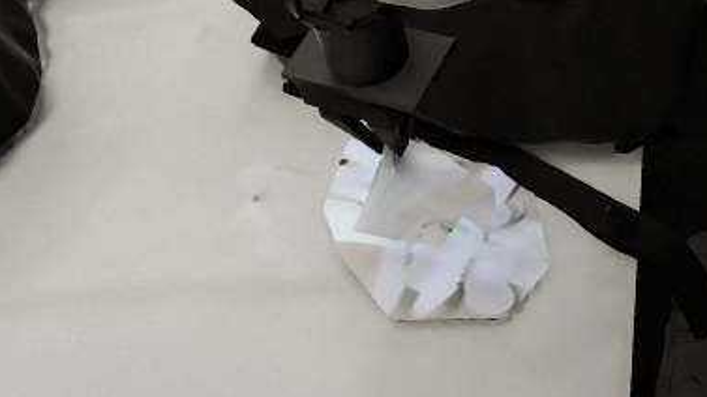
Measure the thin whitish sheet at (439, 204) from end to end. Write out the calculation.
Physical span ≈ 9.6 cm
Edges: (372, 179), (489, 224)
Span in pixels = √((489 - 372)² + (224 - 179)²) = 125 px
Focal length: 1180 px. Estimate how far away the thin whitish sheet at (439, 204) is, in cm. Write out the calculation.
Depth = focal length × physical span / span in pixels = 1180 × 9.6 / 125 = 90.6 cm
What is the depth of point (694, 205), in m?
2.03
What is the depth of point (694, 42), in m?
1.00
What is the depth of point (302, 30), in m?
1.04
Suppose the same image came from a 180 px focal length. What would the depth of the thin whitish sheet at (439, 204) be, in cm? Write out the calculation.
Depth = focal length × physical span / span in pixels = 180 × 9.6 / 125 = 13.8 cm
